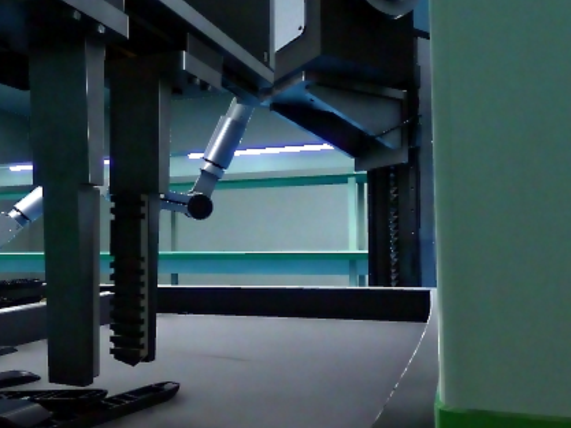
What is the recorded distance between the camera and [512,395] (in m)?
0.059

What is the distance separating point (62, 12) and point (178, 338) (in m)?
0.210

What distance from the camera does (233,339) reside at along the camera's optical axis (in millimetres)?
286

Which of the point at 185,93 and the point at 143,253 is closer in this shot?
the point at 143,253

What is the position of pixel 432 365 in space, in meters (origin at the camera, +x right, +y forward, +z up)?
(0.040, 0.130, -0.042)

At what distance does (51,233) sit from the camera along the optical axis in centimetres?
13.9

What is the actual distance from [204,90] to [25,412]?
0.113 metres

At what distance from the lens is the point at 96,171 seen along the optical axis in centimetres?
13.7

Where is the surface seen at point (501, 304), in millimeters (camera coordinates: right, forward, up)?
(27, 60, -11)

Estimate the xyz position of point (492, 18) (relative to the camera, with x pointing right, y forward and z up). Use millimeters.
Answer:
(26, 62, 25)

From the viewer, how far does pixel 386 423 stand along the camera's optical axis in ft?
0.293

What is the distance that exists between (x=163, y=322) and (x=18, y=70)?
23.1 cm

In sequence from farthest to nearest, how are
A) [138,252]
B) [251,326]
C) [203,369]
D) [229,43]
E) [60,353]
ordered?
1. [251,326]
2. [203,369]
3. [229,43]
4. [138,252]
5. [60,353]

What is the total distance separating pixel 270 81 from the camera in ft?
0.718

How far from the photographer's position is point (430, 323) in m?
0.198

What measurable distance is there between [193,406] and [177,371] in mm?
52

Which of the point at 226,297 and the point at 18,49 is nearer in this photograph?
the point at 18,49

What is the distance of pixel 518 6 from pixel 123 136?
13.5 cm

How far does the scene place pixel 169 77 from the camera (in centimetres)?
16.9

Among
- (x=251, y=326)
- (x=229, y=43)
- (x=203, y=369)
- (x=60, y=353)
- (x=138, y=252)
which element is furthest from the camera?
(x=251, y=326)

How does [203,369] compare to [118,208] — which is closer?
[118,208]

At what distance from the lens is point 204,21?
169mm
